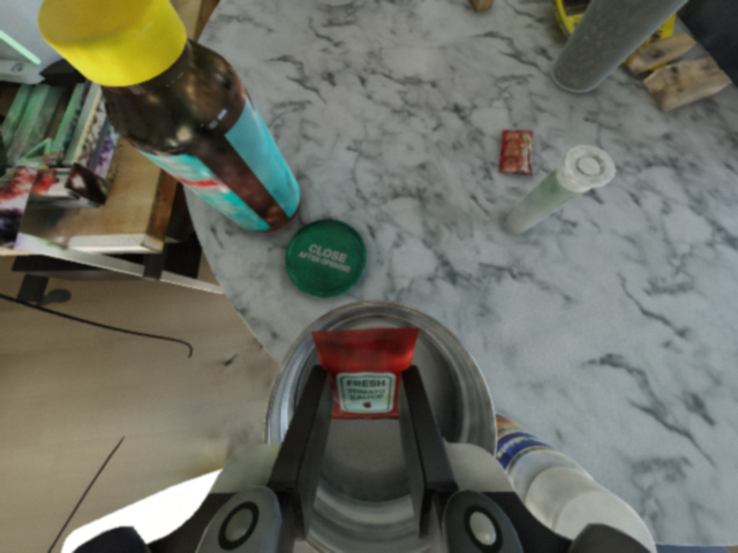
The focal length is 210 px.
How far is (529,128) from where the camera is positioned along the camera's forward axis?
269mm

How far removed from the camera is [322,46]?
1.020ft

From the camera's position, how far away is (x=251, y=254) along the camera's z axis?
0.780 ft

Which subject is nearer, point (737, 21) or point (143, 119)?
point (143, 119)

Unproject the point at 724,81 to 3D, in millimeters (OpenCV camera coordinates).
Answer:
(432, -237, 260)

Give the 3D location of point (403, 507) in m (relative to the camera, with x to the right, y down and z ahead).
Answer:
(0.015, 0.103, 0.096)

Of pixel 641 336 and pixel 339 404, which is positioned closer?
pixel 339 404

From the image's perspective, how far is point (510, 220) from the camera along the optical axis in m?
0.225

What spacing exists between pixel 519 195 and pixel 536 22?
0.962 ft

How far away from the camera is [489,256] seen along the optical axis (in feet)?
0.757

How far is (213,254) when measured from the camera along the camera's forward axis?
239 millimetres

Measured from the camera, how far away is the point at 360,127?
27.5 centimetres

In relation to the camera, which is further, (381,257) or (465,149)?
(465,149)

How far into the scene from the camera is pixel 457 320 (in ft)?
0.708

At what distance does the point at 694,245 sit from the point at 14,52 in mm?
840

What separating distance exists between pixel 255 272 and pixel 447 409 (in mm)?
217

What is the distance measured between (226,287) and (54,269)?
1011 mm
